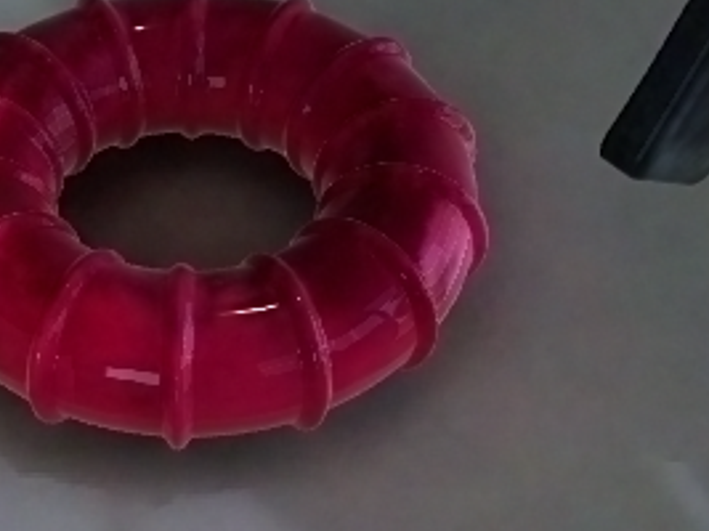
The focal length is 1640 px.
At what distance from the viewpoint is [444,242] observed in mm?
251

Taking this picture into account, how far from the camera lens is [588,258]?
0.284 meters

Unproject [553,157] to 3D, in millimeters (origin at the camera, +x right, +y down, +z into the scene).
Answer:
(35, -19, 301)

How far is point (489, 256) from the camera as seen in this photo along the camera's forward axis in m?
0.283

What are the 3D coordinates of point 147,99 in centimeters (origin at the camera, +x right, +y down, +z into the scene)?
(-3.5, -2.8, 27.9)

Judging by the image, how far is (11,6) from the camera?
0.322 metres

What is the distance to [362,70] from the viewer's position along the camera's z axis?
0.893ft

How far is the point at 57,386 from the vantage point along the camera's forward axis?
234 mm

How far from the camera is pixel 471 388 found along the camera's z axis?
0.858 ft

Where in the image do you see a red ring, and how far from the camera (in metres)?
(280, 346), 0.233 metres

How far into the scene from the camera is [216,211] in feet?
0.937
